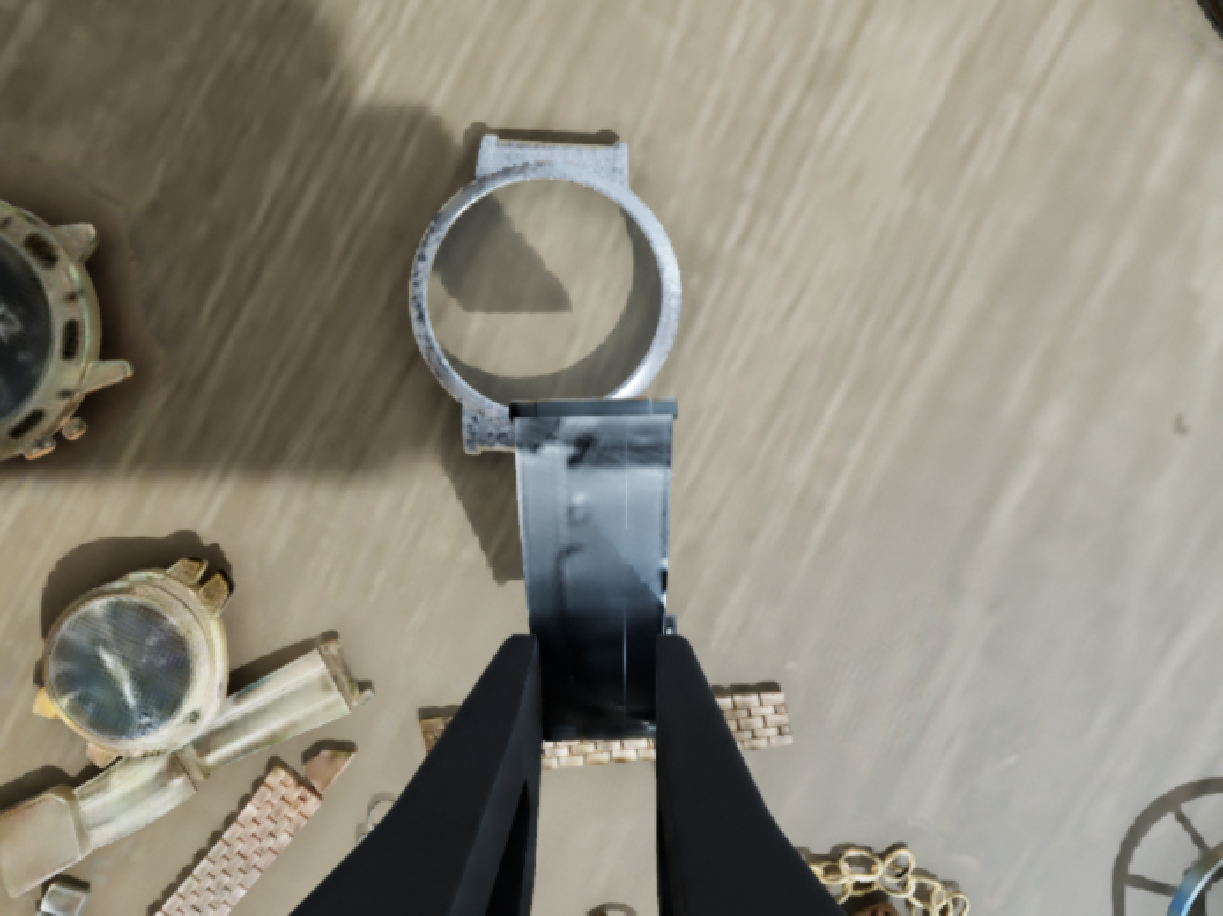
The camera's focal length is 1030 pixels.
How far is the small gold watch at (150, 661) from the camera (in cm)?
17.0
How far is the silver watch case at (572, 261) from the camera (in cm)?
17.9
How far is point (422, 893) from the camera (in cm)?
7.1
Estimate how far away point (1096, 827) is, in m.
0.188
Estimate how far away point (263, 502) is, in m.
0.189
